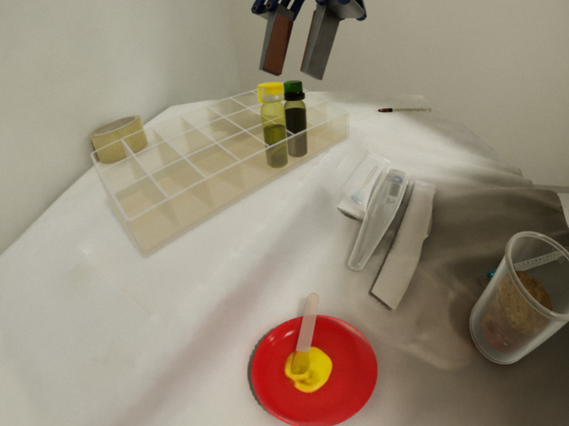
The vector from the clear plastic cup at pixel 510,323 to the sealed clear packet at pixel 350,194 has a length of 156 millimetres.
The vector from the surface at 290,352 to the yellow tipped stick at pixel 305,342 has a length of 10 millimetres.
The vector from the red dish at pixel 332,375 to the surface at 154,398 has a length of 88 millimetres.
